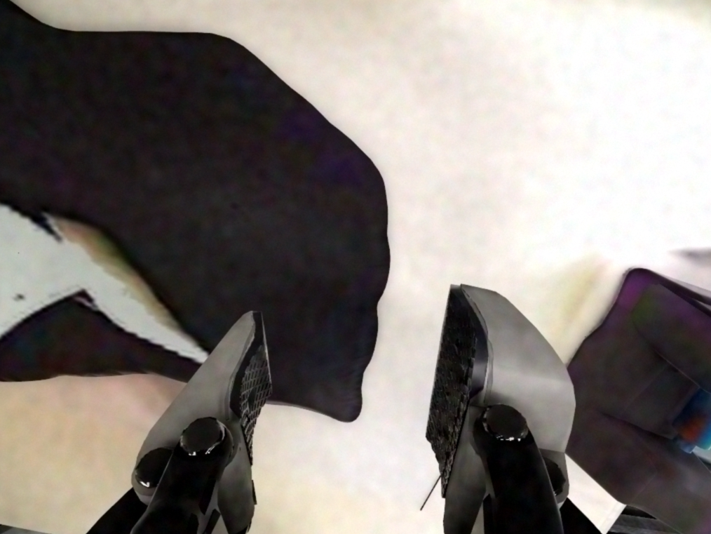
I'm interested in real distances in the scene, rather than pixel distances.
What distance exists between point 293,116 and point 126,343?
0.536 ft

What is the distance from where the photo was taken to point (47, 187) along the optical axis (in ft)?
0.710

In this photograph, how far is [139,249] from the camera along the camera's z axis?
9.00 inches

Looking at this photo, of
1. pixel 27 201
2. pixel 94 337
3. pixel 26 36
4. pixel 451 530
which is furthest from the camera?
pixel 94 337

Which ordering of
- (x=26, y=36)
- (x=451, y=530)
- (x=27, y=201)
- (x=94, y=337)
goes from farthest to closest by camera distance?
(x=94, y=337) → (x=27, y=201) → (x=26, y=36) → (x=451, y=530)

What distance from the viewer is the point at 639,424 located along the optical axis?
0.236 m

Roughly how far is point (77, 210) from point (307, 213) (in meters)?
0.120

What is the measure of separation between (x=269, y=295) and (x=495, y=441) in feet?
0.595

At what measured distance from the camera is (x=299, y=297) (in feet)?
0.789

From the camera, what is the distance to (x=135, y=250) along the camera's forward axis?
229mm

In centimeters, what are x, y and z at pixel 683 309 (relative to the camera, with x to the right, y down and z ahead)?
(16.4, 2.1, 21.1)

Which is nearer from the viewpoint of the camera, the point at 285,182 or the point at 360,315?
the point at 285,182

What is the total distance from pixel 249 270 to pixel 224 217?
0.105 feet

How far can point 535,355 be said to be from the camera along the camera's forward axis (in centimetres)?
8.3

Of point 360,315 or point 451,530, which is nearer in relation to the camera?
point 451,530

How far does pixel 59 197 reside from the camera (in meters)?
0.218

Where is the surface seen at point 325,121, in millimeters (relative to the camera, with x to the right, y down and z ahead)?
(-15, -73, 213)

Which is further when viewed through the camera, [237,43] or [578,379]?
[578,379]

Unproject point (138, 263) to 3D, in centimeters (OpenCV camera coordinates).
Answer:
(-11.8, -0.2, 23.1)

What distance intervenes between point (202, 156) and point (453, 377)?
0.170 m

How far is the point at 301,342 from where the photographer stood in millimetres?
251

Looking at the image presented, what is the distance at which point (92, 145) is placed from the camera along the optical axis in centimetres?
21.0

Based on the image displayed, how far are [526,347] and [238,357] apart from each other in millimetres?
66
